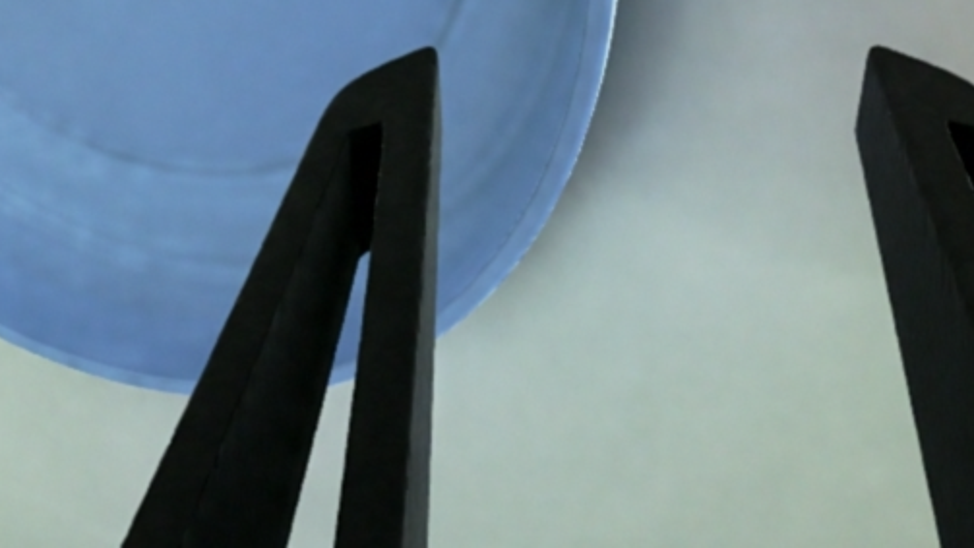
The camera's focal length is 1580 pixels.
The point at (177, 159): still ahead of the fingertips after they advance 60 mm in the direction they face?
Options: No | Yes
Yes

Relative to my fingertips, how far to the side is the point at (177, 159)?
Options: 67 mm right | 67 mm left
67 mm left

